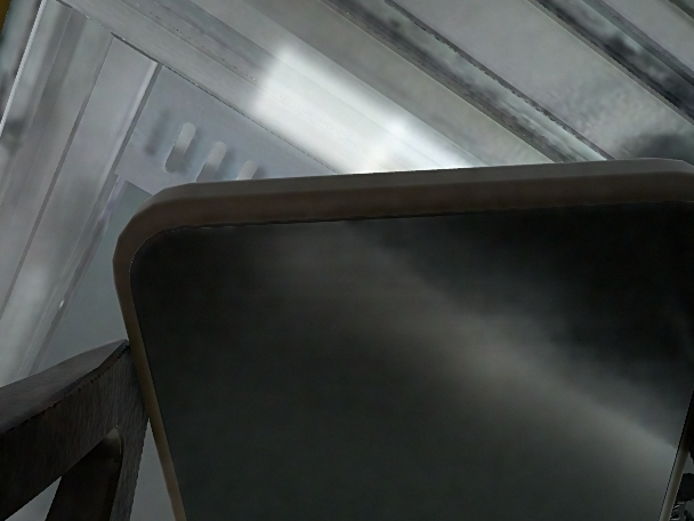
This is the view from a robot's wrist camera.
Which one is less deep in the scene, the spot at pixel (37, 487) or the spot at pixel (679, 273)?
That's the spot at pixel (37, 487).
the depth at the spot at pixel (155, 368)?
About 8.4 cm from the camera.
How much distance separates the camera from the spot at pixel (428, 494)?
The depth is 9.4 cm.
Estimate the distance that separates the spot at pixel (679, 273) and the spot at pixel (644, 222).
0.9 cm or so.
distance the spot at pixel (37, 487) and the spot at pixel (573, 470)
I'd say 7.1 cm.
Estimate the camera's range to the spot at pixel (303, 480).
I'd estimate 9.3 cm.
